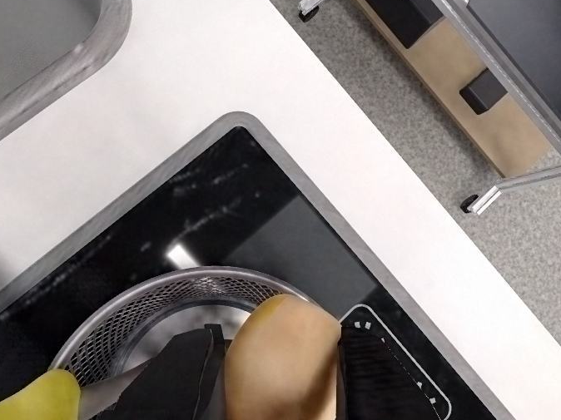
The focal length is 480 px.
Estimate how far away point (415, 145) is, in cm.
97.7
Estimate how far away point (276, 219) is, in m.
0.219
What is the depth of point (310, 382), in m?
0.100
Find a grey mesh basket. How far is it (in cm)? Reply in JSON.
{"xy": [144, 341], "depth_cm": 20.1}
